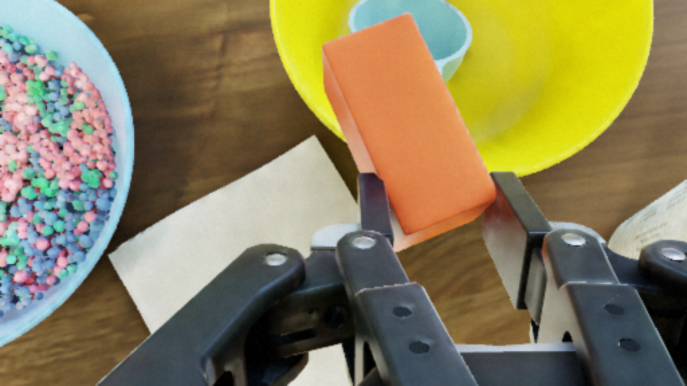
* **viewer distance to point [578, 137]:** 10 inches
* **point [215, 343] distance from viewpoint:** 4 inches
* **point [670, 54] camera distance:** 13 inches
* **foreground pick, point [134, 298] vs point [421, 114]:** Point [421, 114]
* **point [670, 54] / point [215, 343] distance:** 13 inches
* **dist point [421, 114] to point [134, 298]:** 8 inches
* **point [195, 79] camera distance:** 13 inches
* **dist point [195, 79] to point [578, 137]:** 8 inches
